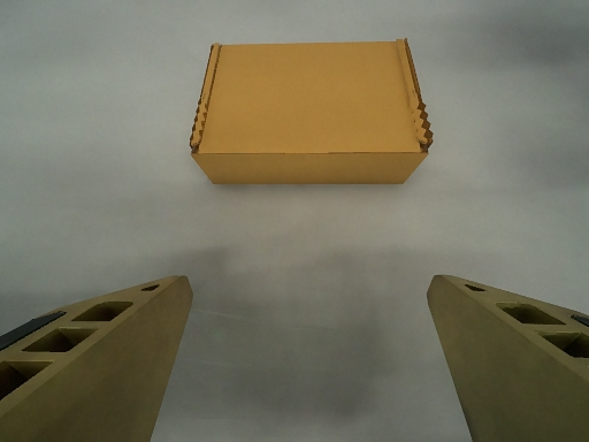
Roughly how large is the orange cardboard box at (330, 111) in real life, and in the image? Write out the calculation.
Actual span ≈ 14.7 cm
Edge pixels: (195, 116), (424, 109)
Apparent span = √((424 - 195)² + (116 - 109)²) = 229 px
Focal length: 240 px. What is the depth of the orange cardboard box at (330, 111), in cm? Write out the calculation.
Depth = focal length × actual span / apparent span = 240 × 14.7 / 229 = 15.4 cm
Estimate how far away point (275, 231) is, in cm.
16.8
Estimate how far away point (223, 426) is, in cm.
12.7
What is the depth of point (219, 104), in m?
0.16
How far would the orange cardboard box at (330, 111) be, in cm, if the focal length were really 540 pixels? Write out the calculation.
Depth = focal length × actual span / apparent span = 540 × 14.7 / 229 = 34.7 cm
